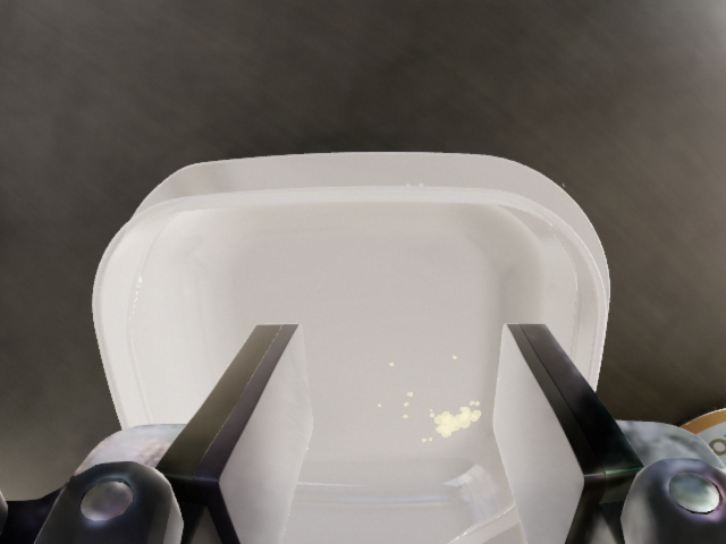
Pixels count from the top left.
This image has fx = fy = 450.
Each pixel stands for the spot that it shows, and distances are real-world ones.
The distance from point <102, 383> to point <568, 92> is 13.9 cm.
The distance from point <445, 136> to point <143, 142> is 6.7 cm.
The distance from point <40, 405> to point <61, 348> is 2.8 cm.
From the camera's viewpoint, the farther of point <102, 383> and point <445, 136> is point <102, 383>.
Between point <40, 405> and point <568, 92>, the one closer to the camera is point <568, 92>.
